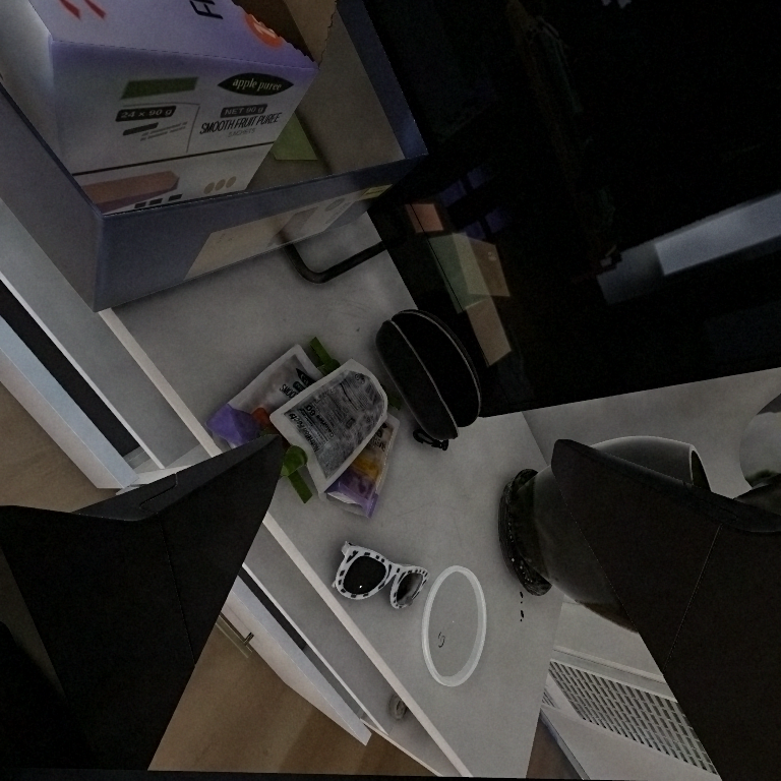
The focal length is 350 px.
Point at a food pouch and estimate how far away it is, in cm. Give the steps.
Location: (331, 406)
Edge pixels: (302, 390), (353, 460)
Apparent size = √((353 - 302)² + (460 - 390)²) = 87 px
Physical size ≈ 7.8 cm
Distance from the camera = focal length · physical size / apparent size = 350 · 7.8 / 87 = 31.4 cm
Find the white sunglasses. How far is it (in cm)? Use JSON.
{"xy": [357, 566], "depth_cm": 30.5}
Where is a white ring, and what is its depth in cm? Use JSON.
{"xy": [454, 628], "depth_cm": 40.6}
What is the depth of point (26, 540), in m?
0.040
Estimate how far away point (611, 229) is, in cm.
28.7
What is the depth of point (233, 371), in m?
0.286
